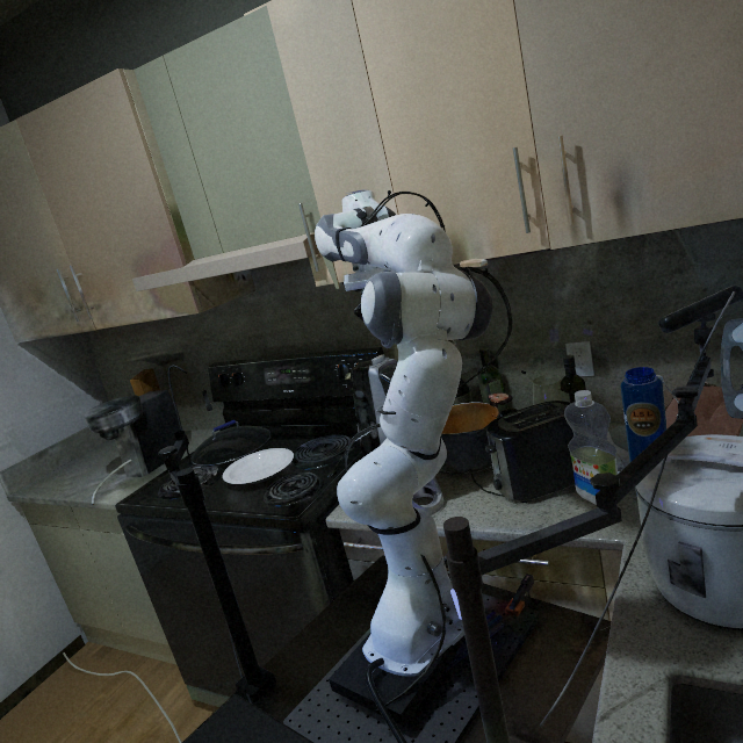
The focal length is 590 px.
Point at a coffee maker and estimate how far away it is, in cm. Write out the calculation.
Position in the image: (146, 420)
Edge pixels: (122, 397), (138, 477)
Apparent span = √((138 - 122)² + (477 - 397)²) = 82 px
Real span ≈ 32.0 cm
Depth = focal length · real span / apparent span = 590 · 32.0 / 82 = 230.2 cm
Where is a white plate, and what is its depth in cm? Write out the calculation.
Position in the image: (250, 473)
Edge pixels: (222, 479), (293, 455)
Apparent span = √((293 - 222)² + (479 - 455)²) = 75 px
Real span ≈ 23.4 cm
Depth = focal length · real span / apparent span = 590 · 23.4 / 75 = 184.1 cm
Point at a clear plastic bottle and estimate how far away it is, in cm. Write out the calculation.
Position in the image: (584, 427)
Edge pixels: (570, 450), (610, 443)
Apparent span = √((610 - 570)² + (450 - 443)²) = 41 px
Real span ≈ 9.8 cm
Depth = focal length · real span / apparent span = 590 · 9.8 / 41 = 141.0 cm
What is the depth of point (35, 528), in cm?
251.7
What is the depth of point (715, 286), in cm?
154.5
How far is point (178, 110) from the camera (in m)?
1.794
